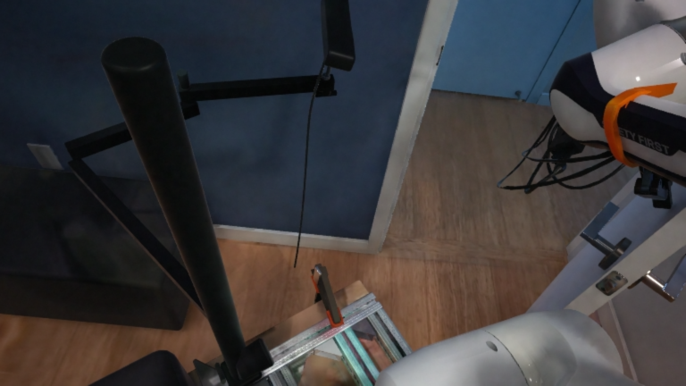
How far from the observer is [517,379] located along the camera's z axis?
1.245ft

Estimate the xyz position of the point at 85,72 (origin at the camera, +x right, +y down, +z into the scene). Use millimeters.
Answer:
(-693, -323, 1164)

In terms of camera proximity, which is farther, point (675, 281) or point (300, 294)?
point (300, 294)

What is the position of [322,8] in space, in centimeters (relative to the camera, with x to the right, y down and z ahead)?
(-3.3, -30.0, 70.5)

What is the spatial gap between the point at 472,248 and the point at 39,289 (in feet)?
5.118

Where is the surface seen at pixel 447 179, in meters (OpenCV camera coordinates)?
(0.502, -0.066, 2.070)

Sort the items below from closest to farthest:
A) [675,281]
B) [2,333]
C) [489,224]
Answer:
[675,281]
[2,333]
[489,224]

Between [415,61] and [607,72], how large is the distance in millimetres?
669

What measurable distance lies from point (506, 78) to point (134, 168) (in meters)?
1.922

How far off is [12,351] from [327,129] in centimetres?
127.6

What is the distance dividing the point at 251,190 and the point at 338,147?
387mm

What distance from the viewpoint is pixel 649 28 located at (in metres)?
0.432

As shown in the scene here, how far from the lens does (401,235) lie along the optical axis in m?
1.848

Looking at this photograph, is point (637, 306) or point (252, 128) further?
point (637, 306)

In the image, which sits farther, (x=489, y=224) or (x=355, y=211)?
(x=489, y=224)

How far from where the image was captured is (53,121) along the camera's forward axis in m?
1.319

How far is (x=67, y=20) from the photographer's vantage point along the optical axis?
1.045 metres

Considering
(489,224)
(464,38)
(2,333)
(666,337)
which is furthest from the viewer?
(464,38)

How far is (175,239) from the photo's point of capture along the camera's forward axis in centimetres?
37.9

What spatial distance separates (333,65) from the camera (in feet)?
2.081

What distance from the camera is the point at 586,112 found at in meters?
0.423

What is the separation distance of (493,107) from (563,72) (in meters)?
2.103

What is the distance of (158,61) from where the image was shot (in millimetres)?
244
